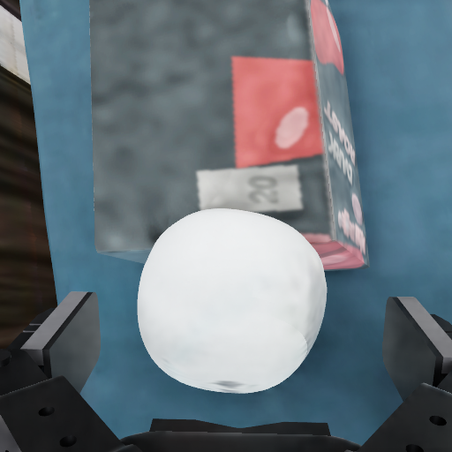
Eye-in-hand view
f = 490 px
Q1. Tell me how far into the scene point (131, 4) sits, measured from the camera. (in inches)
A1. 7.2

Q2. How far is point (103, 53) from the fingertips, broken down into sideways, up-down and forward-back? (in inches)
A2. 2.0 left / 3.2 up / 2.0 forward

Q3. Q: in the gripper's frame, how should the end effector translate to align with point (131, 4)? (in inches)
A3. 1.6 left / 3.9 up

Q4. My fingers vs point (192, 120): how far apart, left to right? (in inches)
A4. 0.7 left

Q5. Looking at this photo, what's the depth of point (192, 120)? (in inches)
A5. 6.6

